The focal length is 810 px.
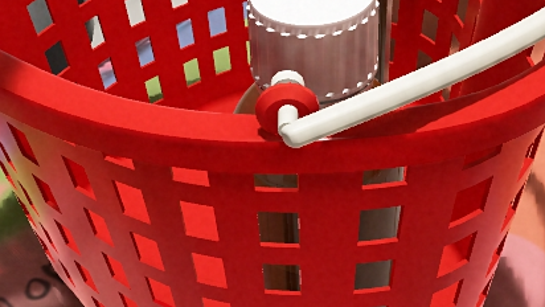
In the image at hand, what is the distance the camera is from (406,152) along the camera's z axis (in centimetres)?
14.1

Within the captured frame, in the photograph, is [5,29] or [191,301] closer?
[191,301]

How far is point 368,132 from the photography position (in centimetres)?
13.9

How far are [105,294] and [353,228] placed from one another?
0.094m

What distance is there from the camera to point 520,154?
0.172 metres

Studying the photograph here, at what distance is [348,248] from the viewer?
0.171 m

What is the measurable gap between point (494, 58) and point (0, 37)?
17.6 cm

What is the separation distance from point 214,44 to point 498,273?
14.6 cm

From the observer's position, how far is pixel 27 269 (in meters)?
0.292

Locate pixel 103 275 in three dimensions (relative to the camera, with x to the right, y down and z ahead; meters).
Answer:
(-0.046, 0.034, 0.219)

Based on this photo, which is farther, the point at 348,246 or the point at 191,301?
the point at 191,301

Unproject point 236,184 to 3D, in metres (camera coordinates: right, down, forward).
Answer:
(-0.007, 0.006, 0.159)

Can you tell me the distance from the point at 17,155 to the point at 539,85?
12.7 cm

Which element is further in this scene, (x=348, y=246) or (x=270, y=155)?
(x=348, y=246)

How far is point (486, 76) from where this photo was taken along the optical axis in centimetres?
24.1

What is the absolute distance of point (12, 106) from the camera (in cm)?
15.7

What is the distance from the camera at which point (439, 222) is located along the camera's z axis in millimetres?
171

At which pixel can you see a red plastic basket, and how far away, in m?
(191, 261), 0.183 m
